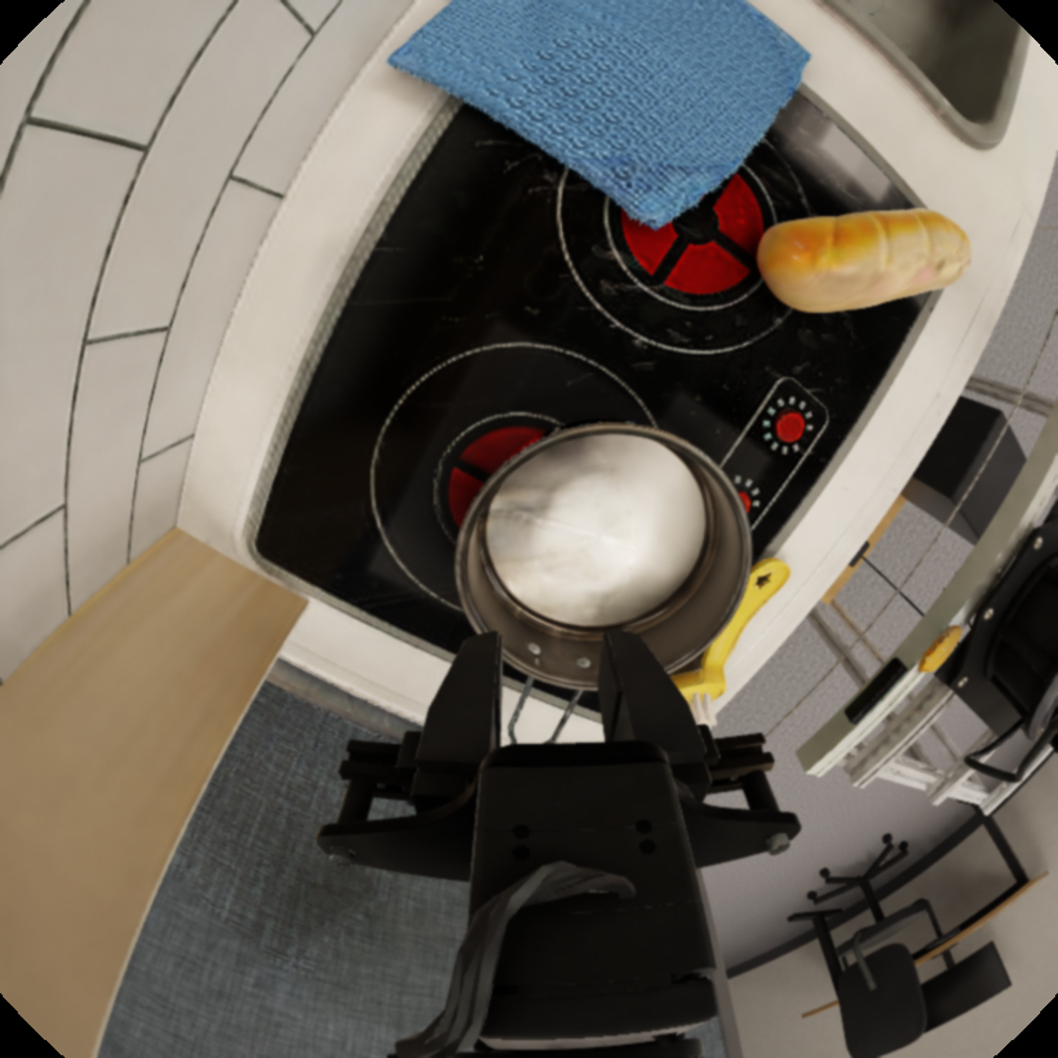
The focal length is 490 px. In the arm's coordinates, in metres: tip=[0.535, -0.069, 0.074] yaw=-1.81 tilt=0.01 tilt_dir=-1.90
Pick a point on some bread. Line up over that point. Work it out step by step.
Bread: pixel (818, 255)
Where the gripper would land: (546, 574)
Gap right in the picture: about 0.079 m
Gap up in the picture: about 0.120 m
Picture right, in the arm's axes = (cos(yaw), sin(yaw)) = (cos(-1.81), sin(-1.81)) = (-0.237, -0.972)
Picture up, in the arm's axes = (-sin(yaw), cos(yaw)) = (0.972, -0.237)
Move = gap right * picture right + gap up * picture up = 0.079 * (-0.237, -0.972) + 0.120 * (0.972, -0.237) = (0.098, -0.105) m
Goal = tip + move = (0.535, -0.069) + (0.098, -0.105) = (0.633, -0.174) m
Length of the move = sqrt(0.098^2 + (-0.105)^2) = 0.144 m
Lined up to begin with (within 0.02 m)? 0.144 >= 0.02, so no
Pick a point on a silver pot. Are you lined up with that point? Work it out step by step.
Silver pot: pixel (543, 539)
Where the gripper would land: (546, 574)
Gap right in the picture: about -0.002 m
Gap up in the picture: about 0.015 m
Picture right, in the arm's axes = (cos(yaw), sin(yaw)) = (cos(-1.81), sin(-1.81)) = (-0.237, -0.972)
Picture up, in the arm's axes = (-sin(yaw), cos(yaw)) = (0.972, -0.237)
Move = gap right * picture right + gap up * picture up = -0.002 * (-0.237, -0.972) + 0.015 * (0.972, -0.237) = (0.015, -0.002) m
Goal = tip + move = (0.535, -0.069) + (0.015, -0.002) = (0.550, -0.071) m
Length of the move = sqrt(0.015^2 + (-0.002)^2) = 0.015 m
Lined up (within 0.02 m)? 0.015 < 0.02, so yes
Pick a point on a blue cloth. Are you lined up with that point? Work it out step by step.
Blue cloth: pixel (613, 101)
Where the gripper would land: (546, 574)
Gap right in the picture: about 0.019 m
Gap up in the picture: about 0.169 m
Picture right, in the arm's axes = (cos(yaw), sin(yaw)) = (cos(-1.81), sin(-1.81)) = (-0.237, -0.972)
Picture up, in the arm's axes = (-sin(yaw), cos(yaw)) = (0.972, -0.237)
Move = gap right * picture right + gap up * picture up = 0.019 * (-0.237, -0.972) + 0.169 * (0.972, -0.237) = (0.160, -0.059) m
Goal = tip + move = (0.535, -0.069) + (0.160, -0.059) = (0.695, -0.128) m
Length of the move = sqrt(0.160^2 + (-0.059)^2) = 0.171 m
Lined up (within 0.02 m)? 0.171 >= 0.02, so no
